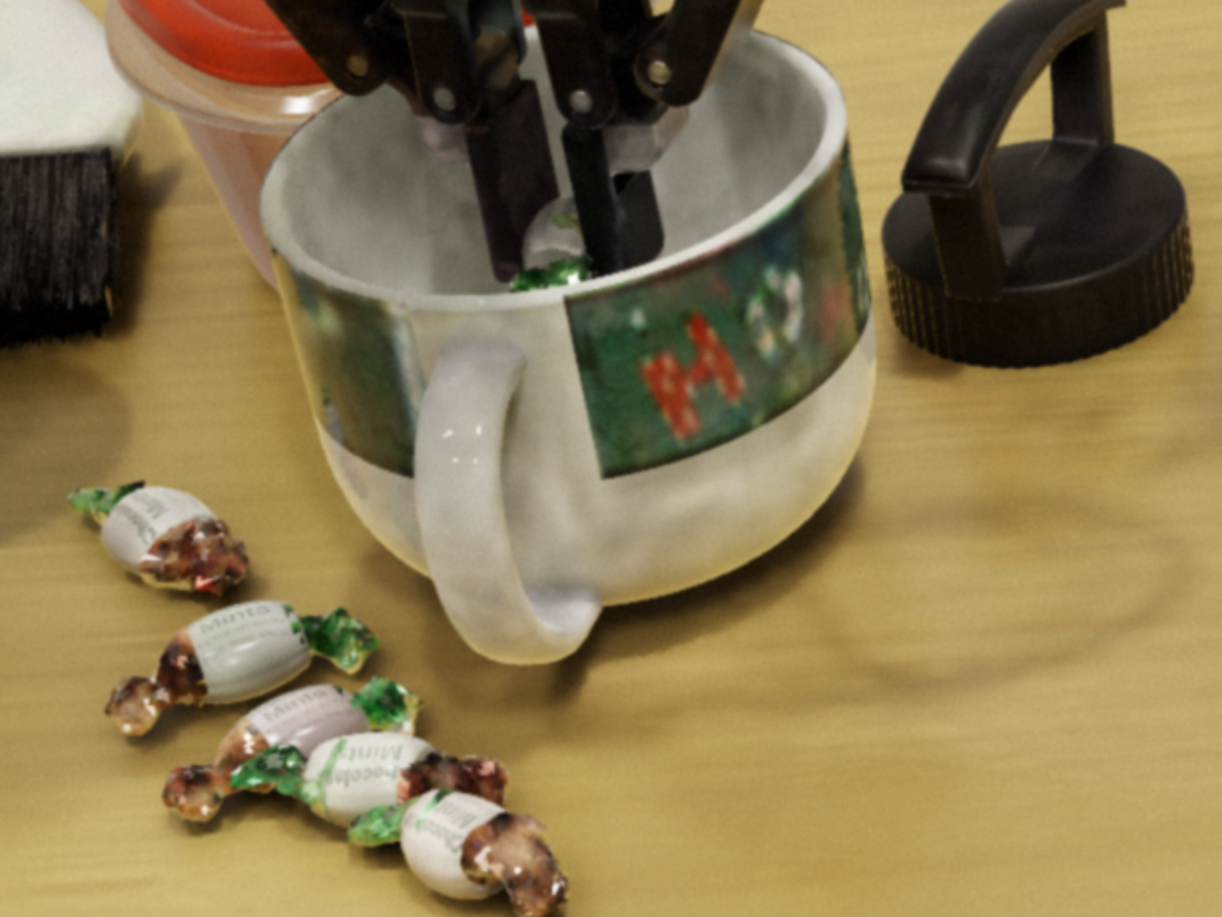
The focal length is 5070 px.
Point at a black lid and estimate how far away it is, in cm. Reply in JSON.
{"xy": [1015, 228], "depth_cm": 111.0}
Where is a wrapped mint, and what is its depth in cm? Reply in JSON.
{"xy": [162, 523], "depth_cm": 106.4}
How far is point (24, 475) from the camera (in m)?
1.12
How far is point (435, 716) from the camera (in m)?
1.01
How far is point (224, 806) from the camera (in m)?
1.00
